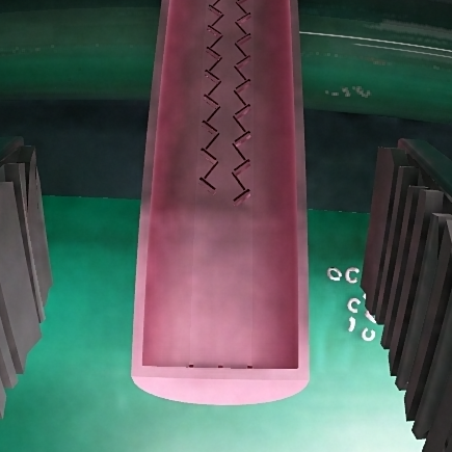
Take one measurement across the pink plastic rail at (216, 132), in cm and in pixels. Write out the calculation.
Actual size ≈ 2.9 cm
Edges: (146, 132), (304, 132)
Size in the image = 304 - 146 = 158 px
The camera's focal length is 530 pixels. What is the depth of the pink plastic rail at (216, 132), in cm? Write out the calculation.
Depth = focal length · actual size / size in the image = 530 · 2.9 / 158 = 9.7 cm
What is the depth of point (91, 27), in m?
0.132
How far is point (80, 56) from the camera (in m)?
0.139
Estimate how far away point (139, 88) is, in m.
0.153
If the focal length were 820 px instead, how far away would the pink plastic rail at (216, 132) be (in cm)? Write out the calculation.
Depth = focal length · actual size / size in the image = 820 · 2.9 / 158 = 15.1 cm
